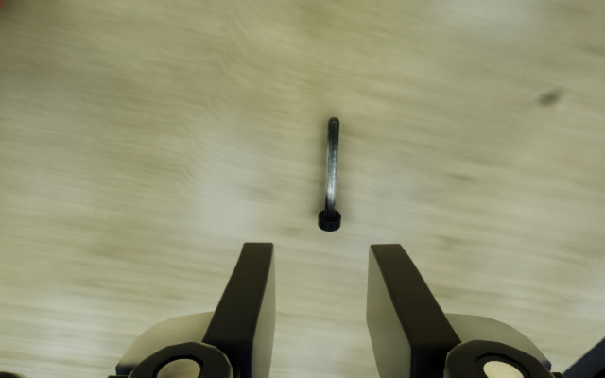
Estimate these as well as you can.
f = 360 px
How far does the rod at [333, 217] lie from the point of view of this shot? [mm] It's 147 millimetres away.
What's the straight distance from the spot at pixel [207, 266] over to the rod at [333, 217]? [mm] Estimated: 68 millimetres.
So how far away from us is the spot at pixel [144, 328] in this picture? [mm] Close to 200 millimetres.
